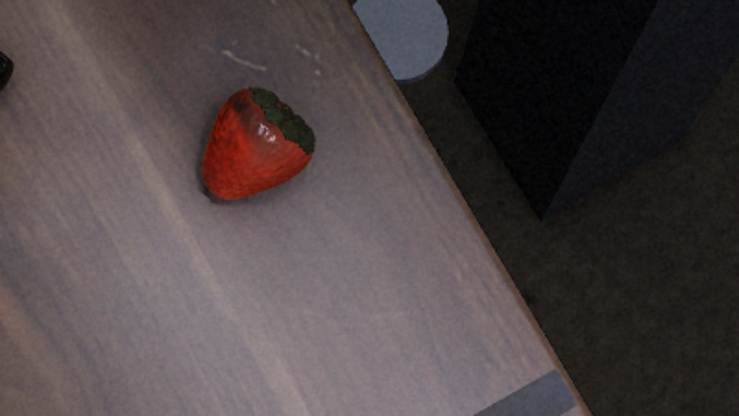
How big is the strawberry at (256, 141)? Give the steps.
Real span ≈ 5.0 cm
Opposite edges: (209, 190), (291, 107)
Span in pixels = √((291 − 209)² + (190 − 107)²) = 117 px
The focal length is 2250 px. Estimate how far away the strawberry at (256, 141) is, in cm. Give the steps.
Depth = focal length × real span / span in pixels = 2250 × 5.0 / 117 = 96.2 cm
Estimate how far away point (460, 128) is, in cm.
189.1
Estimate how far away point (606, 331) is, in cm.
184.8
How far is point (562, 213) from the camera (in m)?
1.877
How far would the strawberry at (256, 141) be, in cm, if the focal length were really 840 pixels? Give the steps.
Depth = focal length × real span / span in pixels = 840 × 5.0 / 117 = 35.9 cm
